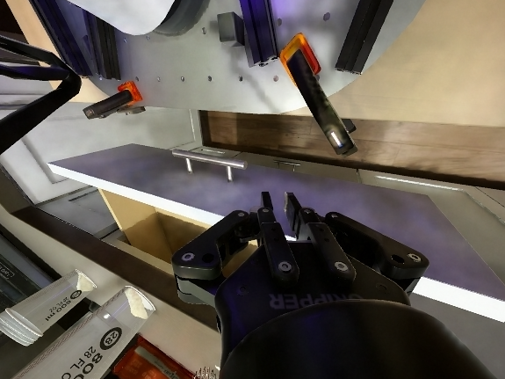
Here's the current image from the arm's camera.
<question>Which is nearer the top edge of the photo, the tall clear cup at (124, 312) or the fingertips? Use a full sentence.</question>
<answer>The fingertips are nearer the top of the photo than the tall clear cup at (124, 312).</answer>
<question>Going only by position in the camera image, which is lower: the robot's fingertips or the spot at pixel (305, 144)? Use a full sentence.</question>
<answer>In the camera image, the robot's fingertips appear lower than the spot at pixel (305, 144).</answer>
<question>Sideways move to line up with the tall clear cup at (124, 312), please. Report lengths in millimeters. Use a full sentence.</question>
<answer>The lateral shift required before the jaws line up with the tall clear cup at (124, 312) is 229 mm to the left.</answer>
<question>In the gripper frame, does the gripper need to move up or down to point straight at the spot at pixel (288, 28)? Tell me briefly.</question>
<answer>Go up.</answer>
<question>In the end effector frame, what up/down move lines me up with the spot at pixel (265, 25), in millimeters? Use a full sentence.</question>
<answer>The up/down move of the end effector in its own frame that lines it up with the spot at pixel (265, 25) is 143 mm up.</answer>
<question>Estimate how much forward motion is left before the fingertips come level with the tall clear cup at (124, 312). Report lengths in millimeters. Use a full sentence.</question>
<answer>The forward offset of the tall clear cup at (124, 312) from the gripper's fingertips along the gripper's axis is 17 mm.</answer>
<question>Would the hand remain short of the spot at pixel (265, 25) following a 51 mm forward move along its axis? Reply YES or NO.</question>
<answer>NO.</answer>
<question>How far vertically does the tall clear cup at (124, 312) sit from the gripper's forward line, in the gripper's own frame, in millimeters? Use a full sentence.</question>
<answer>In the gripper's frame, the tall clear cup at (124, 312) sits relative to its pointing line, up or down, at 199 mm down.</answer>
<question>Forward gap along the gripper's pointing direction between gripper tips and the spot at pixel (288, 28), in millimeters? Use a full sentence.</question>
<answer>The axial distance from the jaws to the spot at pixel (288, 28) is 41 mm.</answer>
